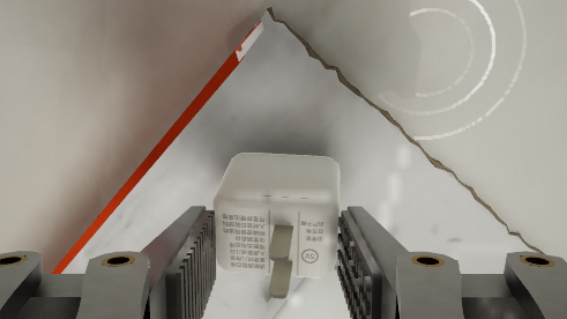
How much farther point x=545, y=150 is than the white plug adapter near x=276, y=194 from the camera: 0.031 meters.
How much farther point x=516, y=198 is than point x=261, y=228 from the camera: 0.042 meters.
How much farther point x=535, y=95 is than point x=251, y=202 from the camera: 0.026 meters.
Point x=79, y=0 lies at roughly 0.177 meters from the camera.
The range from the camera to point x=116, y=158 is 0.203 meters.
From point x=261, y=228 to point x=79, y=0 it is 0.106 meters.
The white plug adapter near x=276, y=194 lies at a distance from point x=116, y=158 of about 0.085 meters.
